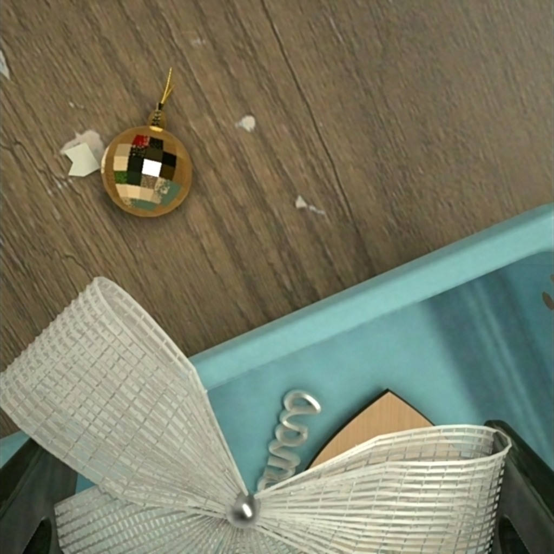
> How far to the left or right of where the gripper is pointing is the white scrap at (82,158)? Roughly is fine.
left 3 inches
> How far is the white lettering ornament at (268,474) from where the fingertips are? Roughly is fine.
6 inches
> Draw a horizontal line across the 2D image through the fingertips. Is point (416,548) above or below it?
below
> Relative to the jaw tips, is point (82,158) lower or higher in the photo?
higher
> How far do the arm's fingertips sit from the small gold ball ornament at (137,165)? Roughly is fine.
5 inches
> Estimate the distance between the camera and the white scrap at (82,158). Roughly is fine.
9 inches
